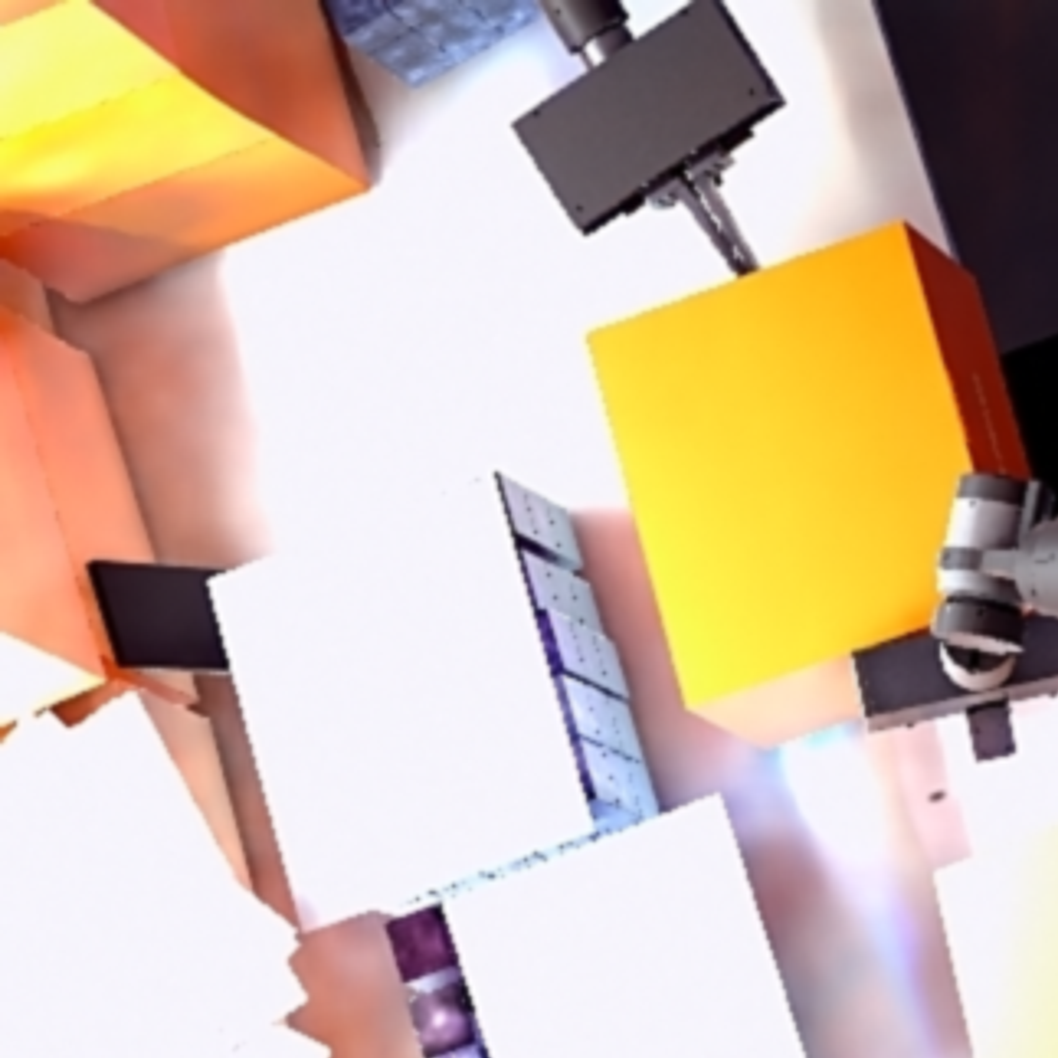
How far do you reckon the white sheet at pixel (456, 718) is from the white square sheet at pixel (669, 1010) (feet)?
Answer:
The distance is about 0.8 feet.
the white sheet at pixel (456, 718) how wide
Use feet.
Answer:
Around 0.7 feet, I'd say.
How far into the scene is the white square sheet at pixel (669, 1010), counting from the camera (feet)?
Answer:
Maybe 14.8 feet.
